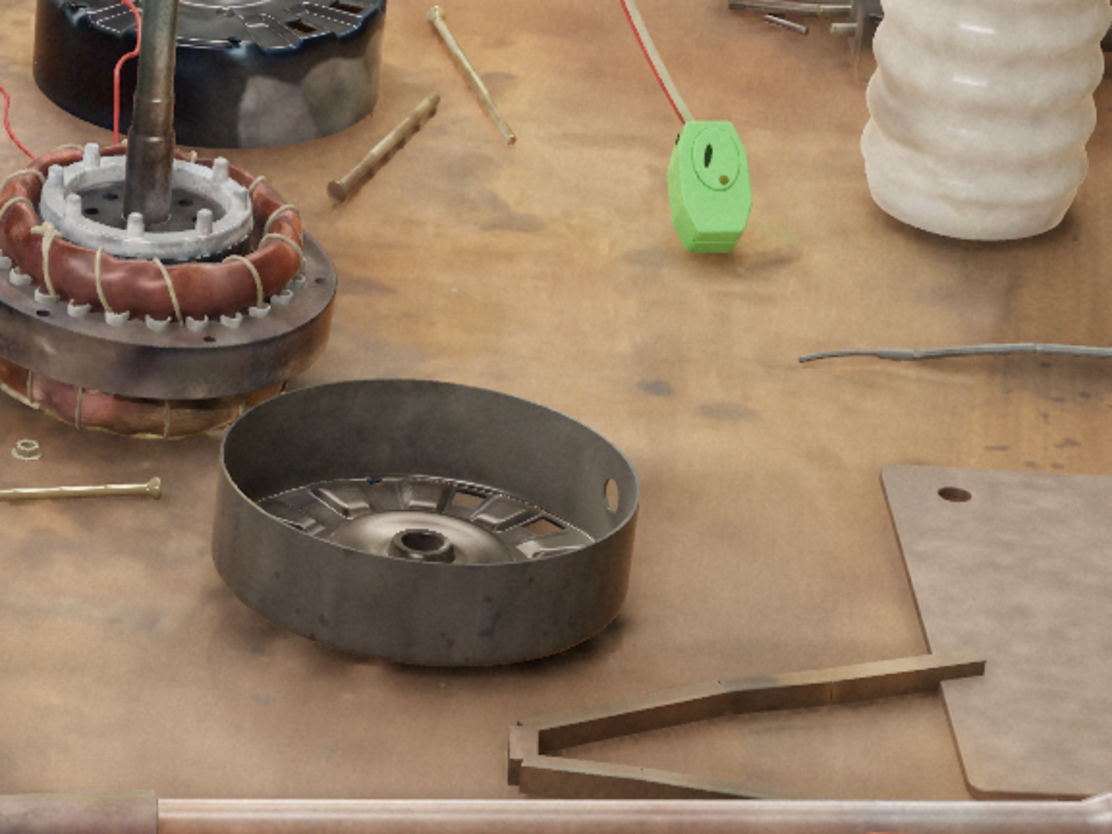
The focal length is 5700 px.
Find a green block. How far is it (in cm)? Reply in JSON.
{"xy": [701, 213], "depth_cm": 216.3}
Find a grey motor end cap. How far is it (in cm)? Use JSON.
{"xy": [421, 560], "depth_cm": 188.8}
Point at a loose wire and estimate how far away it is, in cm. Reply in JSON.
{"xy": [1008, 352], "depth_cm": 210.6}
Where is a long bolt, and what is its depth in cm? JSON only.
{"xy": [76, 491], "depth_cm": 194.8}
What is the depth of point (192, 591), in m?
1.897
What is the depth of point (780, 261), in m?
2.180
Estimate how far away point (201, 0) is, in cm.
224.8
